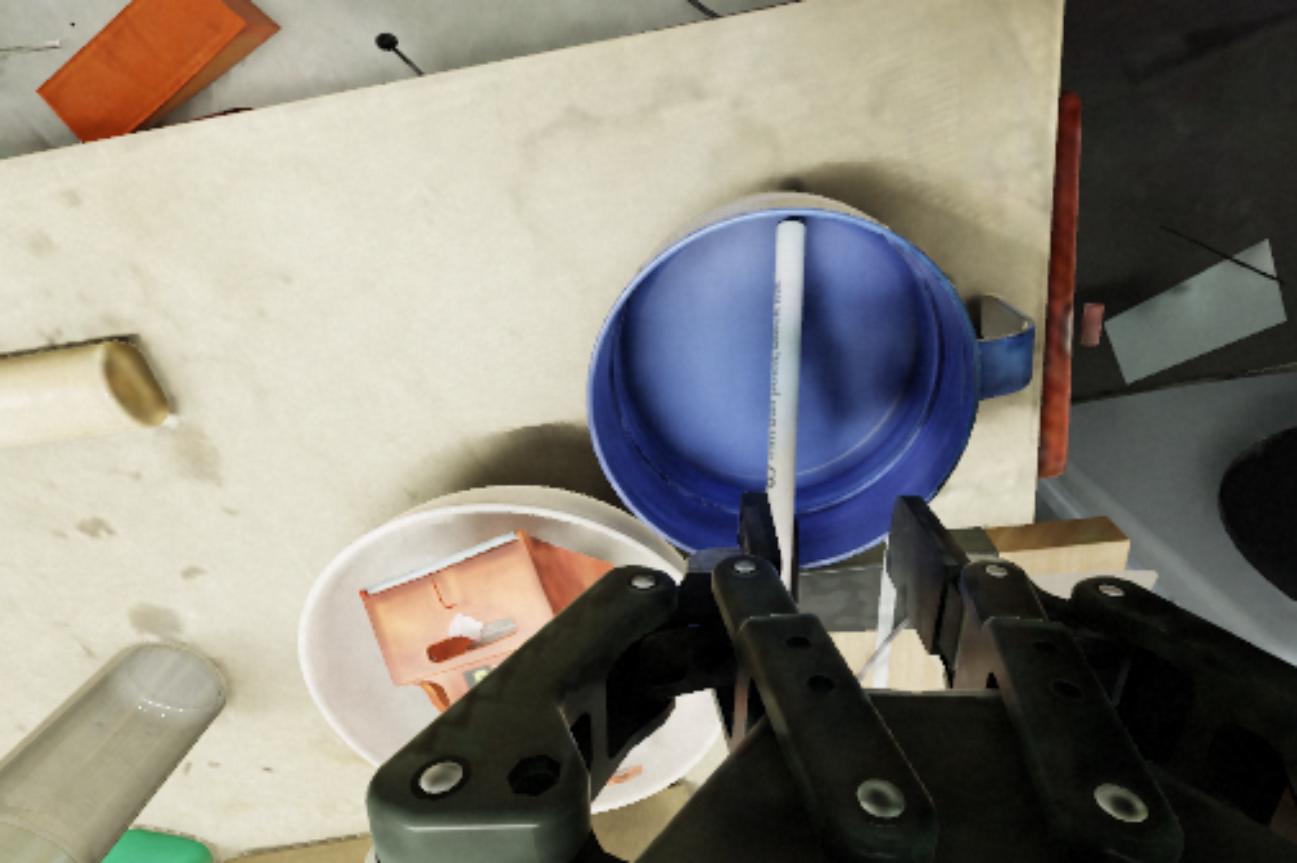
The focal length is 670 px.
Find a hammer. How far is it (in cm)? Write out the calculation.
Location: (121, 391)
Opposite edges: (26, 354), (38, 442)
Size in pixels = √((38 − 26)² + (442 − 354)²) = 89 px
True size ≈ 2.8 cm
Distance = focal length × true size ÷ size in pixels = 670 × 2.8 ÷ 89 = 21.1 cm
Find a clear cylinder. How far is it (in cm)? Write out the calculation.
Location: (106, 784)
Opposite edges: (31, 731), (122, 833)
Size in pixels = √((122 − 31)² + (833 − 731)²) = 137 px
True size ≈ 4.8 cm
Distance = focal length × true size ÷ size in pixels = 670 × 4.8 ÷ 137 = 23.5 cm
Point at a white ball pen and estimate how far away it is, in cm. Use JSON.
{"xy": [782, 419], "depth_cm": 19.8}
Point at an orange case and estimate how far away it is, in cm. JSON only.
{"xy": [150, 34], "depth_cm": 87.3}
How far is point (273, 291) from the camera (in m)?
0.212
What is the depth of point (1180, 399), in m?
1.172
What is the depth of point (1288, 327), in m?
1.229
